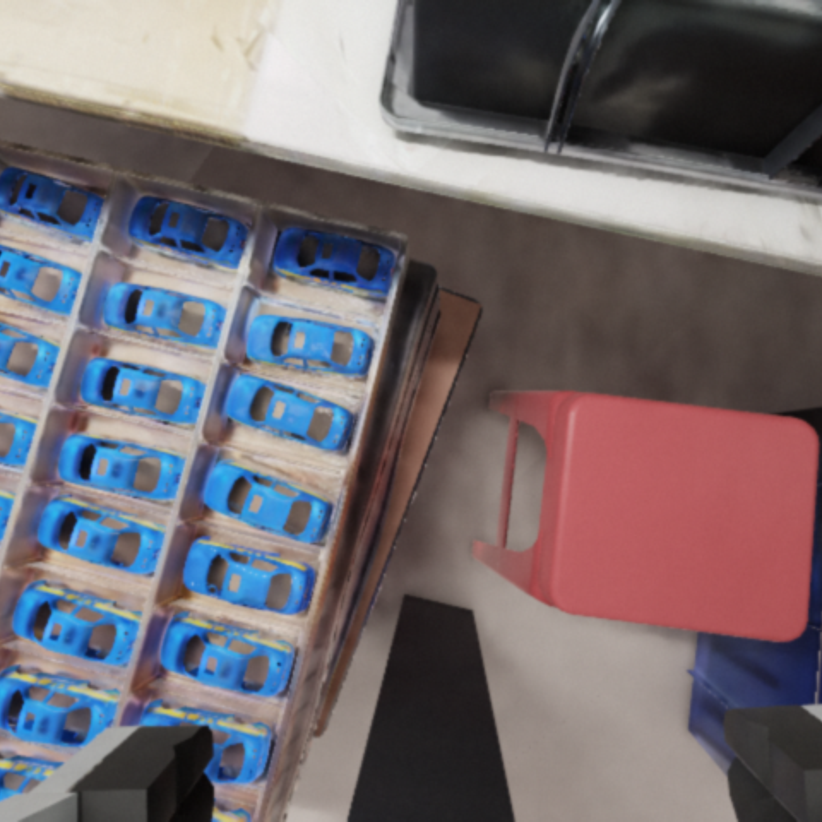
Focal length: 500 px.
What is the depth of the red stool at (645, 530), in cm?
54.0
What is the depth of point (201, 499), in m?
0.50
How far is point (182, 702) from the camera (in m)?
0.49
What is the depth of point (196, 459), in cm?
47.8
